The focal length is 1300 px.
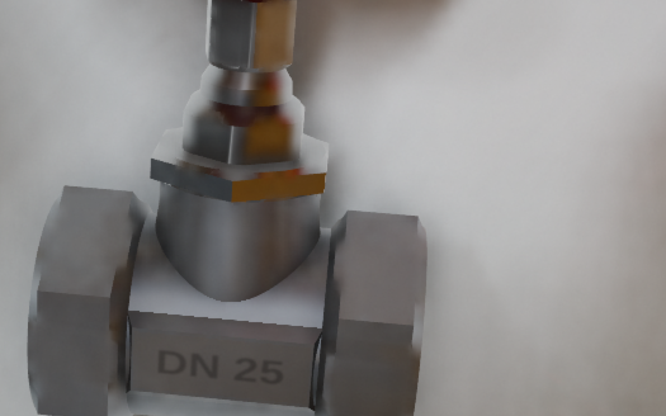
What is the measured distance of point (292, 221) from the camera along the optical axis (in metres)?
0.205

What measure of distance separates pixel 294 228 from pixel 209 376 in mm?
27

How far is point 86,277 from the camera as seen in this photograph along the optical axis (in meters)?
0.202

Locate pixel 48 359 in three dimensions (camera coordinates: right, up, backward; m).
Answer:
(-0.045, -0.024, -0.204)

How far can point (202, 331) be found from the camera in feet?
0.667

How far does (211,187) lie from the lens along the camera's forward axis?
0.653 feet

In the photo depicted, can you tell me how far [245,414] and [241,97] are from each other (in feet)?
0.170

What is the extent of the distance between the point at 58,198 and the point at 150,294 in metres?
0.024

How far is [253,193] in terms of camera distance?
0.652 feet

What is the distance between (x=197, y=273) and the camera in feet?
0.672

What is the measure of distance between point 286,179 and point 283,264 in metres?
0.014

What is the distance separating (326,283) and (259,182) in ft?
0.067

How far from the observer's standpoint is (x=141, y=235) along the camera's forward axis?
211mm

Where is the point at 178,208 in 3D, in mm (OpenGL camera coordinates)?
(-24, 0, -205)

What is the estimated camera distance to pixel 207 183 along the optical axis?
199mm

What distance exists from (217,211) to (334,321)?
0.025 metres

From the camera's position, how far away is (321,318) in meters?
0.205

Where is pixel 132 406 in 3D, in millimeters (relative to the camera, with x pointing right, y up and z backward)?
(-33, -33, -213)
